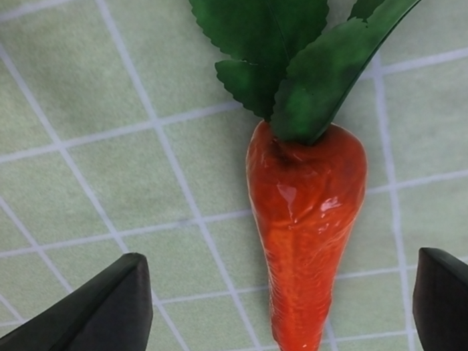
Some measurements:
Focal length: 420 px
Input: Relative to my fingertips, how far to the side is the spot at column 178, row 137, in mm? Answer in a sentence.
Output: For the fingers to line up with the spot at column 178, row 137, the hand should shift 37 millimetres to the left.
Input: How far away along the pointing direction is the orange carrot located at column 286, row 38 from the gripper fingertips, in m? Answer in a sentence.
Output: The forward offset of the orange carrot located at column 286, row 38 from the gripper's fingertips along the tool axis is 0.027 metres.
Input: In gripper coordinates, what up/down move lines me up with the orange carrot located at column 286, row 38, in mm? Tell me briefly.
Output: It's 64 millimetres up.
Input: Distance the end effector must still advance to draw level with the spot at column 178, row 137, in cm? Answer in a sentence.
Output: Ignoring sideways offset, the spot at column 178, row 137 is ahead of the fingertips along the gripper's axis by 4.7 centimetres.
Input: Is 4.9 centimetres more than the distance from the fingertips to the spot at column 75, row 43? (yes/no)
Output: no
